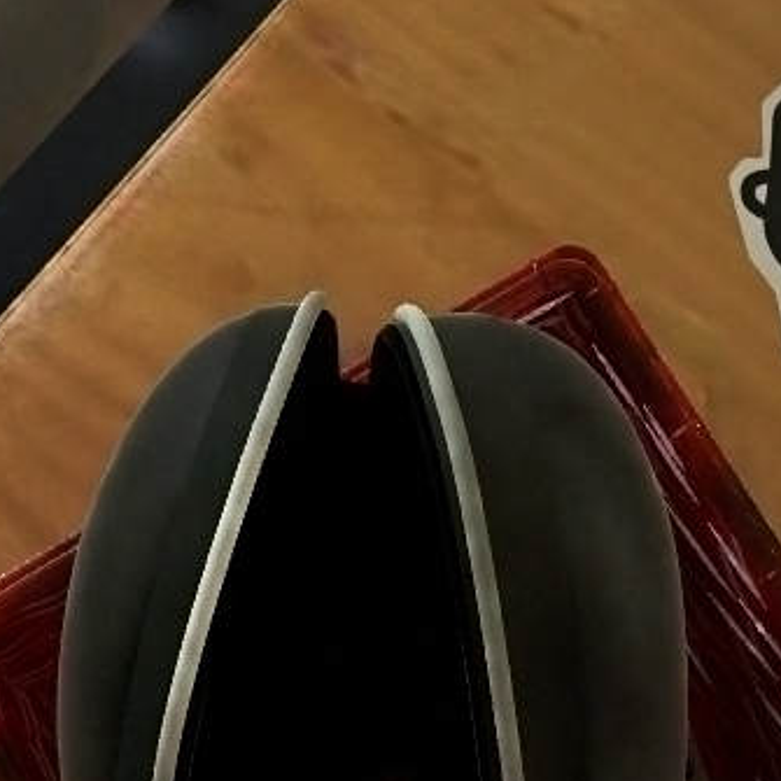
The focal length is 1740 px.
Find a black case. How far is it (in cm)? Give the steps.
Pixel: (322, 518)
Edge pixels: (61, 636), (685, 636)
Apparent size = 685 - 61 = 624 px
Actual size ≈ 7.8 cm
Distance = focal length · actual size / apparent size = 1740 · 7.8 / 624 = 21.8 cm
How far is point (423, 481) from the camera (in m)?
0.235
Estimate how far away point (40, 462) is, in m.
0.368
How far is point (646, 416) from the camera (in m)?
0.300
